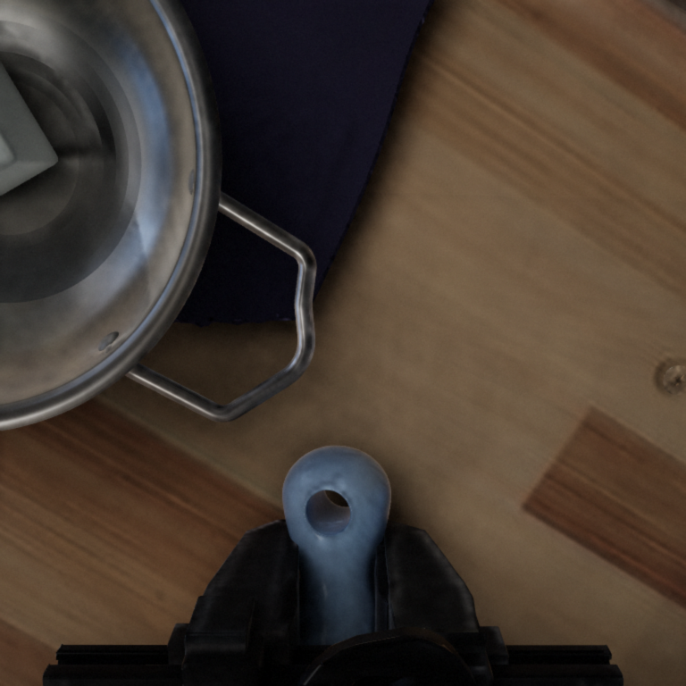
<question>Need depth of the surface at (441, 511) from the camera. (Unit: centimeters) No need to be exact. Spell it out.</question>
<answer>twenty centimetres</answer>
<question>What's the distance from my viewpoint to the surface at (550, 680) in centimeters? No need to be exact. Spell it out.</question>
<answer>fourteen centimetres</answer>
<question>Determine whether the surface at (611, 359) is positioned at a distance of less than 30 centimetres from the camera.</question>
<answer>yes</answer>
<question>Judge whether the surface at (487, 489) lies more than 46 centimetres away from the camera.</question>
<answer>no</answer>
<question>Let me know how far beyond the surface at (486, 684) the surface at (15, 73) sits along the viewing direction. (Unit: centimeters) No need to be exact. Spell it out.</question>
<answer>three centimetres</answer>
